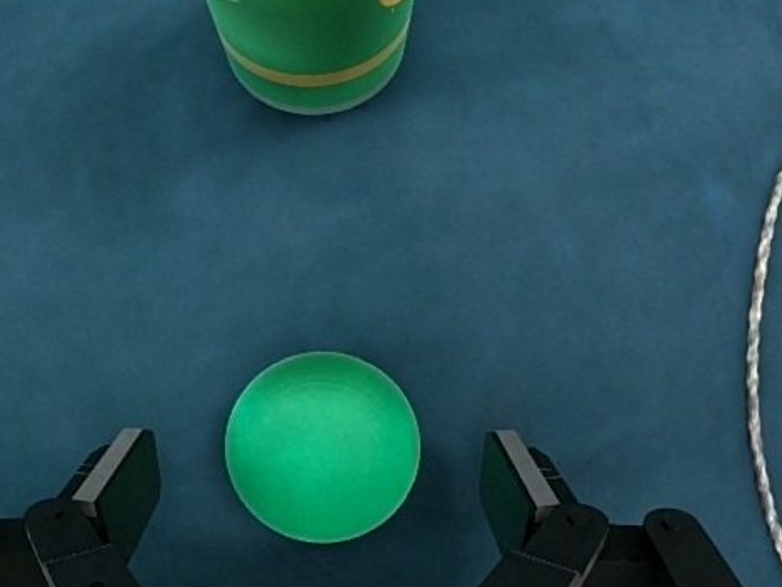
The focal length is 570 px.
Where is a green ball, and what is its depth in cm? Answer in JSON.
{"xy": [284, 441], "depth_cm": 12.3}
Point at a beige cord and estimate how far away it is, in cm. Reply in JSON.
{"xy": [781, 542], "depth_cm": 15.5}
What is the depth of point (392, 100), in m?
0.191
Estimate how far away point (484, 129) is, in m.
0.189
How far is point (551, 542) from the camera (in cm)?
8.7
